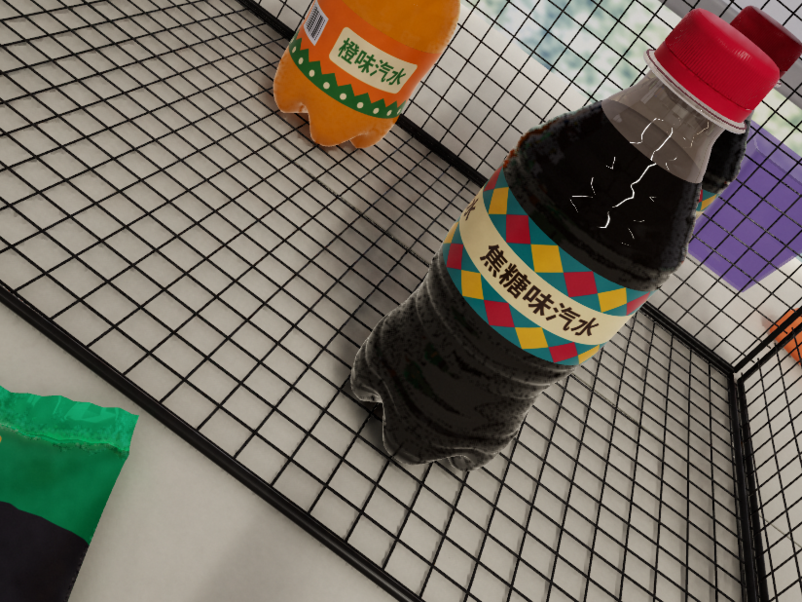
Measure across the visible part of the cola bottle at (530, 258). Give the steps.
Physical size ≈ 5.4 cm
Edge pixels: (467, 207), (618, 329)
Apparent size = √((618 − 467)² + (329 − 207)²) = 194 px
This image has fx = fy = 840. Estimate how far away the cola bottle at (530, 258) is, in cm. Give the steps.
Distance = focal length × physical size ÷ apparent size = 840 × 5.4 ÷ 194 = 23.4 cm
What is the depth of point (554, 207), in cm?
21.3
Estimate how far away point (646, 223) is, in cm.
21.2
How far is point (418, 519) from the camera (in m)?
0.253
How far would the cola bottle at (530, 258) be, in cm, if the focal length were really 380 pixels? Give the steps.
Distance = focal length × physical size ÷ apparent size = 380 × 5.4 ÷ 194 = 10.6 cm
